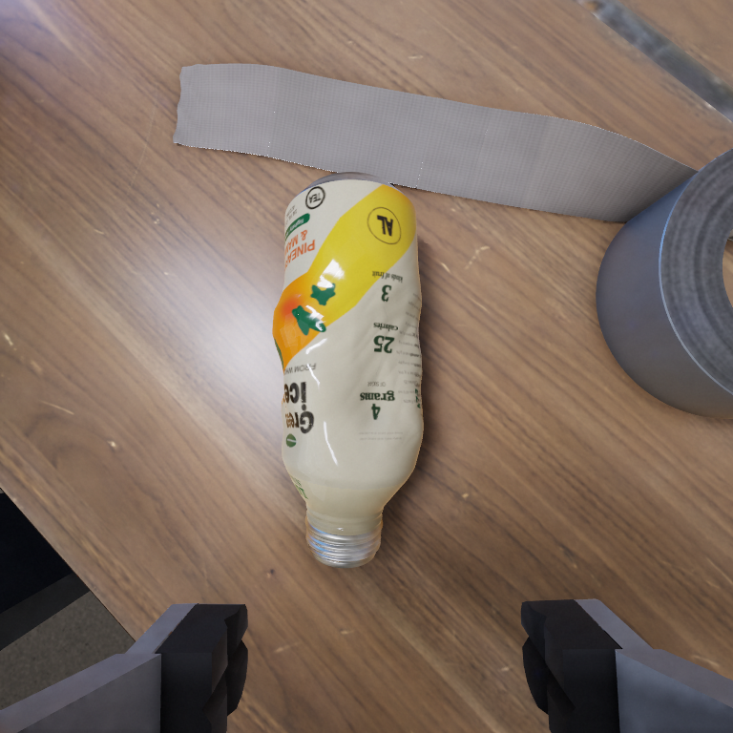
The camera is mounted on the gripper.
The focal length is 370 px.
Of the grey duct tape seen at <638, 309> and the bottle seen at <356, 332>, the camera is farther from the grey duct tape.
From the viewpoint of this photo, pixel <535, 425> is 21.2 centimetres away.
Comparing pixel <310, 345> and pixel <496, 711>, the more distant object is pixel <496, 711>.
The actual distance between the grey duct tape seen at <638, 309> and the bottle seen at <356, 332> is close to 14.1 centimetres.
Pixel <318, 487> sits 15.6 centimetres from the camera.
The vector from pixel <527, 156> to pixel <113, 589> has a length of 33.8 centimetres.
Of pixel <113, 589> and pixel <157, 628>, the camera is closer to pixel <157, 628>.
